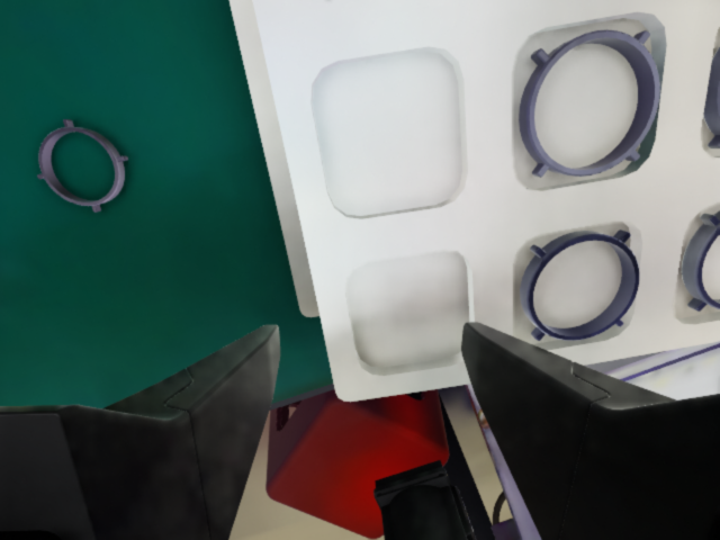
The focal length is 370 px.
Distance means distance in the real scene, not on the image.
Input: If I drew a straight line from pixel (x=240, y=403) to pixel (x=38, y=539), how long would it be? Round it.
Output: ~0.04 m
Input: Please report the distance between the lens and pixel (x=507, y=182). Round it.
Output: ~0.13 m
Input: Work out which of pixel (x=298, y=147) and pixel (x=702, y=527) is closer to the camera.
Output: pixel (x=702, y=527)
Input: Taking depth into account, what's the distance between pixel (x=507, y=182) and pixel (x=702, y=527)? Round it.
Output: ~0.11 m
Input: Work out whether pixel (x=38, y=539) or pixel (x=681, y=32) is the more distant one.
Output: pixel (x=681, y=32)
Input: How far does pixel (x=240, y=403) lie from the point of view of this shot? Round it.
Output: ~0.08 m
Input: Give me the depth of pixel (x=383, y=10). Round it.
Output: ~0.11 m
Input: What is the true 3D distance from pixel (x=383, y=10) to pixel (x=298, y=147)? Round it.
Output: ~0.05 m
